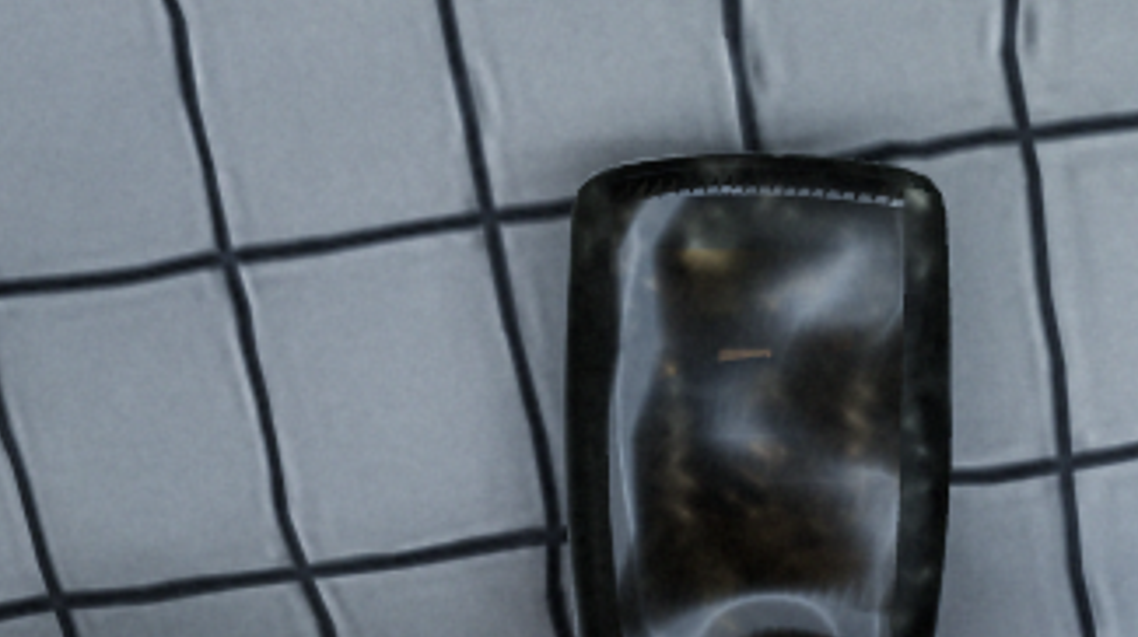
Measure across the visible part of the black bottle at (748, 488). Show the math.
True size ≈ 4.8 cm
Edges: (563, 488), (948, 488)
Apparent size = 948 - 563 = 385 px
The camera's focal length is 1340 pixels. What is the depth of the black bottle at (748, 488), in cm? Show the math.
Distance from the camera = focal length * true size / apparent size = 1340 * 4.8 / 385 = 16.7 cm
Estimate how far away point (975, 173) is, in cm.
18.8
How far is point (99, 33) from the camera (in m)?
0.186
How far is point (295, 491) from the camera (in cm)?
19.8
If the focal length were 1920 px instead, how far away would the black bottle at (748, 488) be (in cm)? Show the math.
Distance from the camera = focal length * true size / apparent size = 1920 * 4.8 / 385 = 23.9 cm
